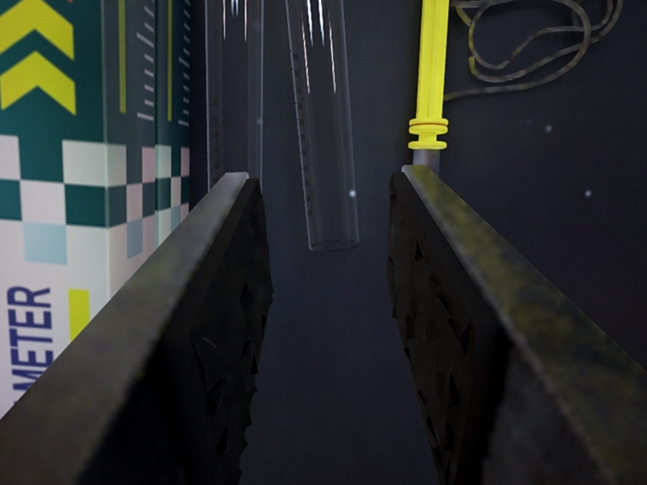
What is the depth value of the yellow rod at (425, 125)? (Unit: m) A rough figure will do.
0.14 metres.
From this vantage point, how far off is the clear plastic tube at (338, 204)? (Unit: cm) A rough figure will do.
14 centimetres.
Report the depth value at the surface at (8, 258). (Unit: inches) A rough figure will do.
4 inches.
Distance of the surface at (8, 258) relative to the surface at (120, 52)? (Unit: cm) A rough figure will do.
6 centimetres.
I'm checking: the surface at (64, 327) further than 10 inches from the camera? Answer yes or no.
No.
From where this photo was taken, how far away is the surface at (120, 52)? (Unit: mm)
103 millimetres.
